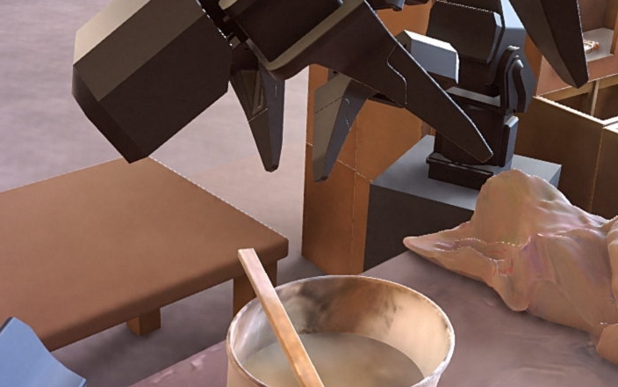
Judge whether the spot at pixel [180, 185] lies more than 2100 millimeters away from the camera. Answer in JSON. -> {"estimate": false}
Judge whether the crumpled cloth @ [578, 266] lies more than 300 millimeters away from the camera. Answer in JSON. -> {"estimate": true}
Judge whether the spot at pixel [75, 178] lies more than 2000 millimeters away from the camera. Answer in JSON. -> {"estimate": false}
